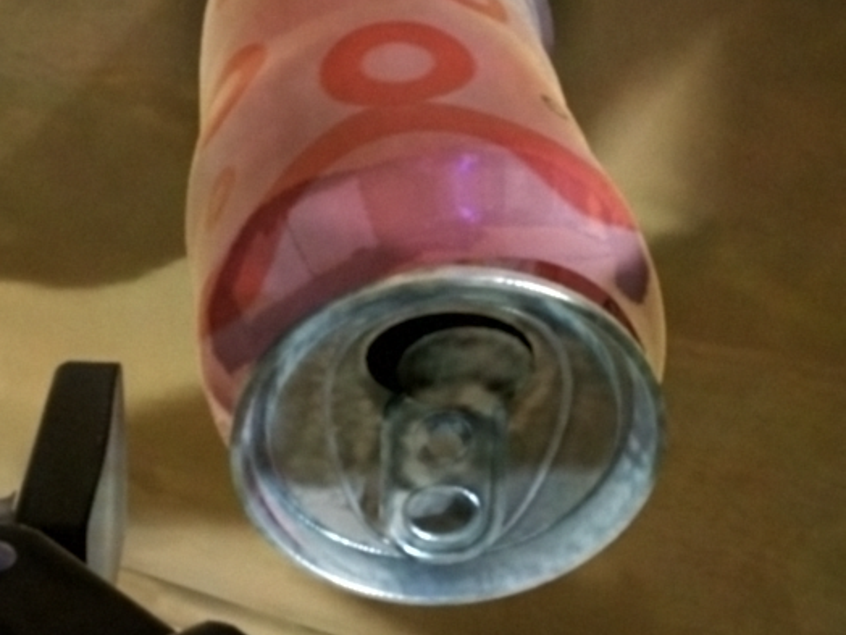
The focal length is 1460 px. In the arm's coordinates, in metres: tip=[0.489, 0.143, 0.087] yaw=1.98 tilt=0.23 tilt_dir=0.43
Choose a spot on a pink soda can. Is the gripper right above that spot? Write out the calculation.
Pink soda can: pixel (470, 348)
Going straight down, the gripper lands at: (494, 358)
Offset right in the image ≈ -0.003 m
Offset up in the image ≈ 0.001 m
Image right, in the arm's axes = (cos(yaw), sin(yaw)) = (cos(1.98), sin(1.98)) = (-0.398, 0.917)
Image up, in the arm's axes = (-sin(yaw), cos(yaw)) = (-0.917, -0.398)
Move = offset right * image right + offset up * image up = -0.003 * (-0.398, 0.917) + 0.001 * (-0.917, -0.398) = (0.000, -0.003) m
Goal = tip + move = (0.489, 0.143) + (0.000, -0.003) = (0.489, 0.140) m
Distance to move = sqrt(0.000^2 + (-0.003)^2) = 0.003 m
Lined up (within 0.02 m)? 0.003 < 0.02, so yes
